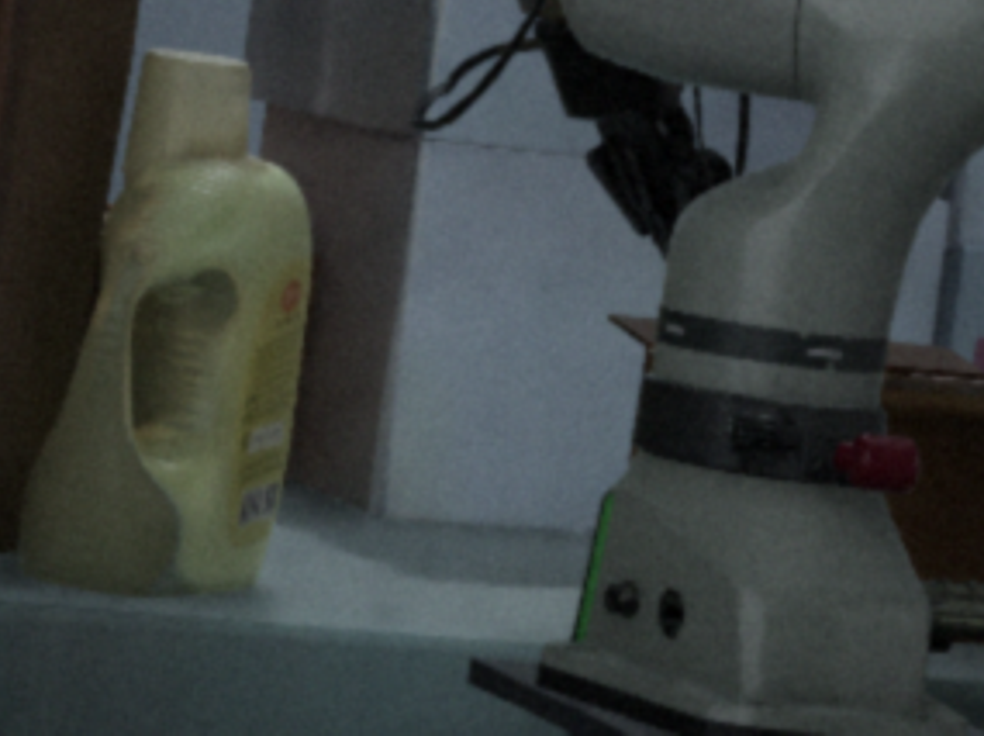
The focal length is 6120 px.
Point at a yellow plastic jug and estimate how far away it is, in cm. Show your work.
Position in the image: (157, 461)
Edge pixels: (129, 597), (226, 159)
Span in the image = sqrt((226 - 129)^2 + (597 - 159)^2) = 449 px
Real span ≈ 22.5 cm
Depth = focal length * real span / span in the image = 6120 * 22.5 / 449 = 306.7 cm
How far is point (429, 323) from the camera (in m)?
3.51
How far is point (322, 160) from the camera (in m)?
3.63
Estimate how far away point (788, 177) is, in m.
2.87
